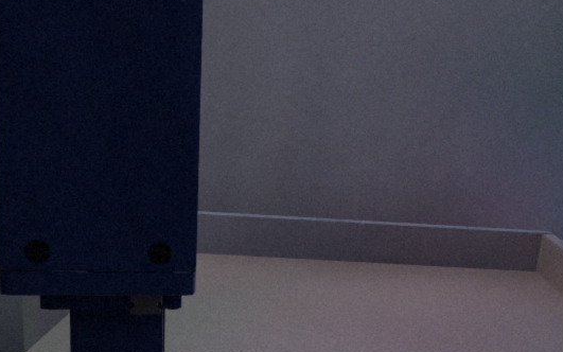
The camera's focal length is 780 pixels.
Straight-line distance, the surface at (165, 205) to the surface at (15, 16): 51 mm.
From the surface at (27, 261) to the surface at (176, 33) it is 62 mm.
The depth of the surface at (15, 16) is 177 mm.
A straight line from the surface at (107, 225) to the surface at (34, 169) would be 20 mm long.
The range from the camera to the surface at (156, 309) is 190 mm.
